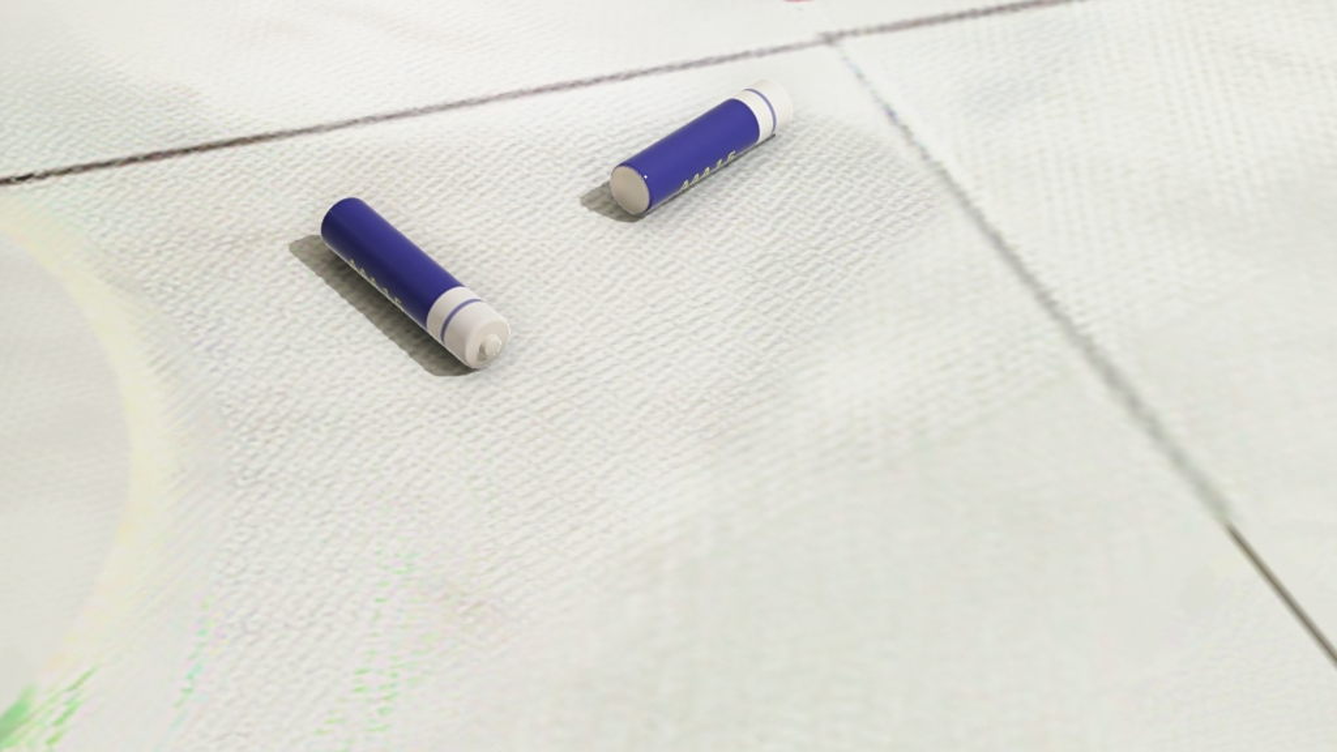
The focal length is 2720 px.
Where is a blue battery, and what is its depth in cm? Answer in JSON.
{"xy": [428, 289], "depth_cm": 47.1}
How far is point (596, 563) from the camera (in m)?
0.437
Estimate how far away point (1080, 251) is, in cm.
51.2
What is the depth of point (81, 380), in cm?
46.0
